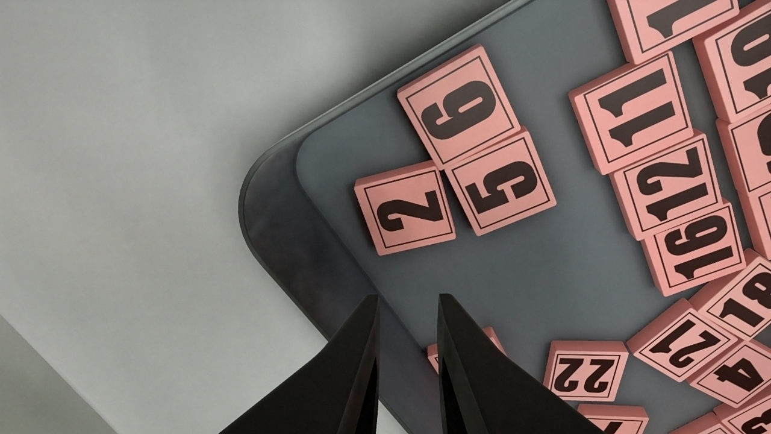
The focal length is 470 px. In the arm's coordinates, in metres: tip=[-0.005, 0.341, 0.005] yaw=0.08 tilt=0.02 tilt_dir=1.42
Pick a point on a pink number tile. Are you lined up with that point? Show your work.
Pink number tile: pixel (414, 214)
Where the gripper would land: (406, 202)
Offset right in the image ≈ 0.003 m
Offset up in the image ≈ -0.005 m
Image right, in the arm's axes = (cos(yaw), sin(yaw)) = (cos(0.08), sin(0.08)) = (0.997, 0.080)
Image up, in the arm's axes = (-sin(yaw), cos(yaw)) = (-0.080, 0.997)
Move = offset right × image right + offset up × image up = 0.003 × (0.997, 0.080) + (-0.005) × (-0.080, 0.997) = (0.003, -0.005) m
Target = tip + move = (-0.005, 0.341) + (0.003, -0.005) = (-0.002, 0.336) m
Distance to move = √(0.003² + (-0.005)²) = 0.006 m
Lined up (within 0.02 m)? 0.006 < 0.02, so yes
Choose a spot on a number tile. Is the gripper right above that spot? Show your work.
Number tile: pixel (514, 172)
Where the gripper would land: (406, 202)
Offset right in the image ≈ 0.036 m
Offset up in the image ≈ 0.011 m
Image right, in the arm's axes = (cos(yaw), sin(yaw)) = (cos(0.08), sin(0.08)) = (0.997, 0.080)
Image up, in the arm's axes = (-sin(yaw), cos(yaw)) = (-0.080, 0.997)
Move = offset right × image right + offset up × image up = 0.036 × (0.997, 0.080) + 0.011 × (-0.080, 0.997) = (0.035, 0.014) m
Target = tip + move = (-0.005, 0.341) + (0.035, 0.014) = (0.030, 0.355) m
Distance to move = √(0.035² + 0.014²) = 0.038 m
Lined up (within 0.02 m)? 0.038 ≥ 0.02, so no
